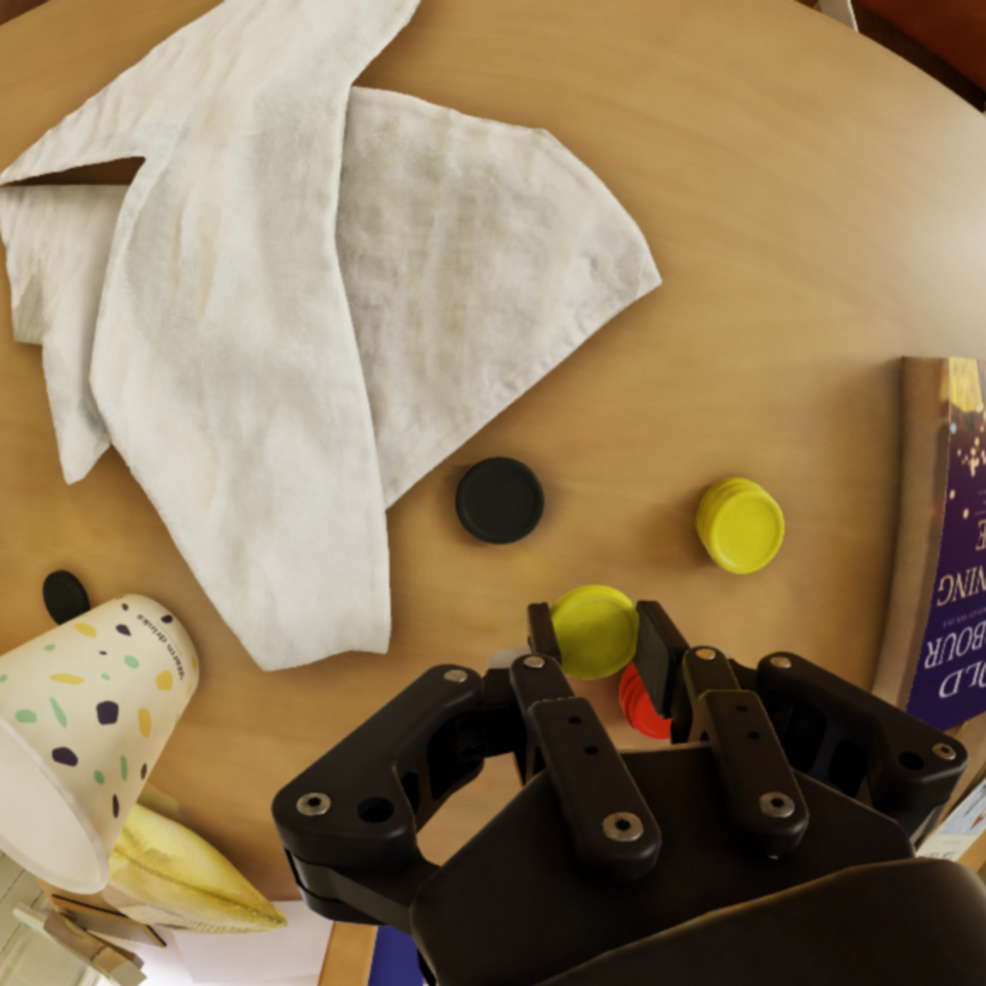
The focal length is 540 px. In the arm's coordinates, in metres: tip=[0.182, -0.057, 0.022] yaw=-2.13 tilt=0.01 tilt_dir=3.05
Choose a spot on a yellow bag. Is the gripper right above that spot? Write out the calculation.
Yellow bag: pixel (154, 845)
Where the gripper would land: (574, 585)
Gap right in the picture ~ -0.220 m
Gap up in the picture ~ -0.153 m
Picture right, in the arm's axes = (cos(yaw), sin(yaw)) = (cos(-2.13), sin(-2.13)) = (-0.531, -0.848)
Picture up, in the arm's axes = (-sin(yaw), cos(yaw)) = (0.848, -0.531)
Move = gap right * picture right + gap up * picture up = -0.220 * (-0.531, -0.848) + (-0.153) * (0.848, -0.531) = (-0.013, 0.268) m
Goal = tip + move = (0.182, -0.057) + (-0.013, 0.268) = (0.169, 0.211) m
Length of the move = sqrt((-0.013)**2 + 0.268**2) = 0.268 m
Lined up (within 0.02 m)? 0.268 >= 0.02, so no
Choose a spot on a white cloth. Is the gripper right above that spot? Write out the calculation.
White cloth: pixel (202, 343)
Where the gripper would land: (574, 585)
Gap right in the picture ~ -0.127 m
Gap up in the picture ~ 0.094 m
Picture right, in the arm's axes = (cos(yaw), sin(yaw)) = (cos(-2.13), sin(-2.13)) = (-0.531, -0.848)
Picture up, in the arm's axes = (-sin(yaw), cos(yaw)) = (0.848, -0.531)
Move = gap right * picture right + gap up * picture up = -0.127 * (-0.531, -0.848) + 0.094 * (0.848, -0.531) = (0.147, 0.058) m
Goal = tip + move = (0.182, -0.057) + (0.147, 0.058) = (0.329, 0.001) m
Length of the move = sqrt(0.147**2 + 0.058**2) = 0.158 m
Lined up (within 0.02 m)? 0.158 >= 0.02, so no
